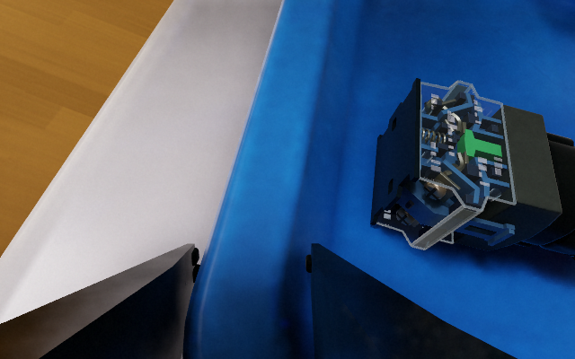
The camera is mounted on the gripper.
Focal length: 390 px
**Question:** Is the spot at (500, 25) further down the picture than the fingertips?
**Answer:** No

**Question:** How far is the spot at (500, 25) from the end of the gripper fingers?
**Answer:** 0.163 metres

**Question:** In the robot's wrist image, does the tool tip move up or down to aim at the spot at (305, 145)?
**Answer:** Up

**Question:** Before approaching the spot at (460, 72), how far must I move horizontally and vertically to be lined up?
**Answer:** 0.074 metres right / 0.041 metres up

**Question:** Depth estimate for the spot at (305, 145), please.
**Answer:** 0.086 metres

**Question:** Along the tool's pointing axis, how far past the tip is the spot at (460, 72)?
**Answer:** 0.082 metres

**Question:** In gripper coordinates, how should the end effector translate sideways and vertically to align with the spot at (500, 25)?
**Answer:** 0.102 metres right / 0.061 metres up

